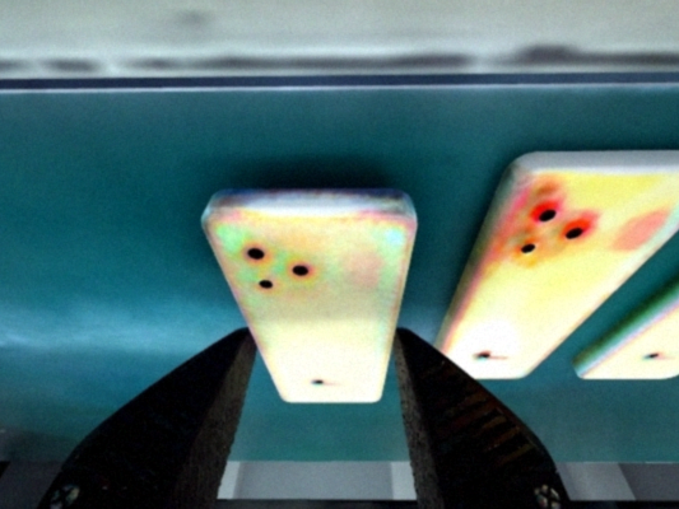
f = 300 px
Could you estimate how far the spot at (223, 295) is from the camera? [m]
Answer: About 0.119 m.
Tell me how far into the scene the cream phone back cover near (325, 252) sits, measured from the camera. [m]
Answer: About 0.074 m.
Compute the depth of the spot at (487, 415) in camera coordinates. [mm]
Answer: About 77 mm.
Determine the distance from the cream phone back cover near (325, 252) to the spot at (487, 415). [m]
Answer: About 0.059 m.
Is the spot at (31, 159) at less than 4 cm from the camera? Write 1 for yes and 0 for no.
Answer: 0
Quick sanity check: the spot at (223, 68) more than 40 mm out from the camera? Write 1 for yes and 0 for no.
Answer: 1
